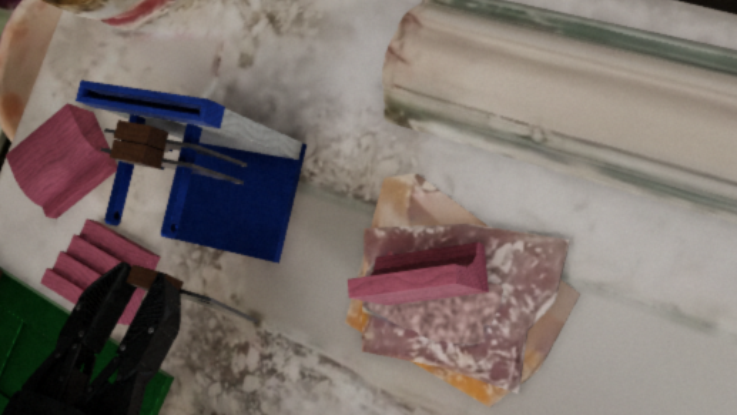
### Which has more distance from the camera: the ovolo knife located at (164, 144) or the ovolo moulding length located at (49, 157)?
The ovolo moulding length

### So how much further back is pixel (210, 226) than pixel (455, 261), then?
14.0 cm

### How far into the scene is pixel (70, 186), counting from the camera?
103.0 cm

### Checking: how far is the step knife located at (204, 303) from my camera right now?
82.7 cm

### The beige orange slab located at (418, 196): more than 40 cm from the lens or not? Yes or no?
Yes

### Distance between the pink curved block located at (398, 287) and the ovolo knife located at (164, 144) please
22.3 cm

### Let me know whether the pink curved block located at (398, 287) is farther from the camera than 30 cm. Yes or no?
Yes

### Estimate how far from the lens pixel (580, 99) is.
80.3 cm

